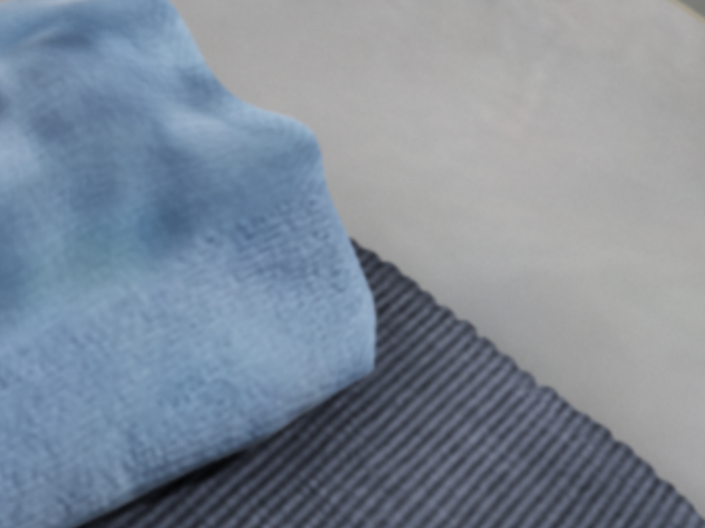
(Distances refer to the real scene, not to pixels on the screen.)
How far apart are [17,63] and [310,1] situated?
17.9 centimetres

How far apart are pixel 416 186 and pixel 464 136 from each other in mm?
33

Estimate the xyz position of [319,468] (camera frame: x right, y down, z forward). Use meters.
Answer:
(-0.007, 0.042, 0.214)

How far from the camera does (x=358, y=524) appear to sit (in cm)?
20.8

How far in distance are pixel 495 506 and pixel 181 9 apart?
0.593 feet

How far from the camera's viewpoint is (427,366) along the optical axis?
0.24 meters

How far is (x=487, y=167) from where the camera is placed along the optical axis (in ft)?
1.01

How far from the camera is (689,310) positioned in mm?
291

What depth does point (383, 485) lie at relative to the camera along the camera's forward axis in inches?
8.49

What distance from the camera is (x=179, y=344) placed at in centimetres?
18.7

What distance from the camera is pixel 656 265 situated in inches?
11.83

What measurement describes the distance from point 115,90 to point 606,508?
13.5 centimetres

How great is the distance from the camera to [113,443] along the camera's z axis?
17.9cm

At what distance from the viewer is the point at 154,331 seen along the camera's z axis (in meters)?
0.18

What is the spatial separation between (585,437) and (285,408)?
0.252ft

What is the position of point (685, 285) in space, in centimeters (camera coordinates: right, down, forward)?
(9.2, 0.6, 29.8)

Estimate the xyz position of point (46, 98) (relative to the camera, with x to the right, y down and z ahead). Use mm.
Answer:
(-52, -28, 173)
